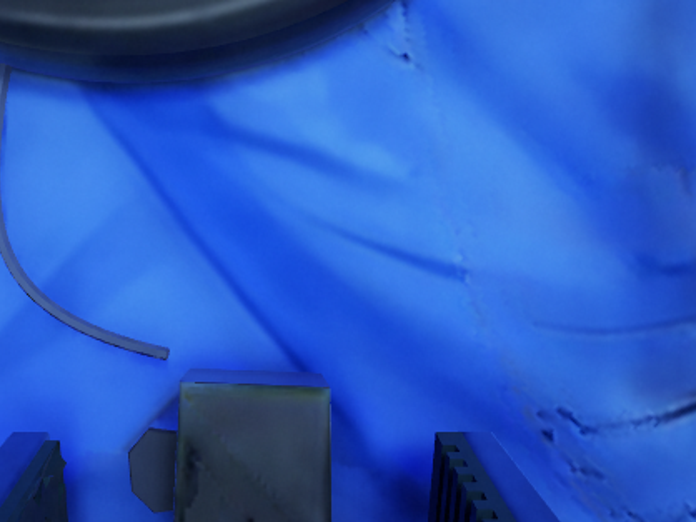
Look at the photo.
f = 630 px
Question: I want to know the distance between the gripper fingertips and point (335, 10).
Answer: ~8.2 cm.

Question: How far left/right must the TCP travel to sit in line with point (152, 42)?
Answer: 1.7 cm left.

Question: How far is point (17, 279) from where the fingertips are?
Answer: ~5.7 cm.

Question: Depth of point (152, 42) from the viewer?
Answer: ~10.4 cm.

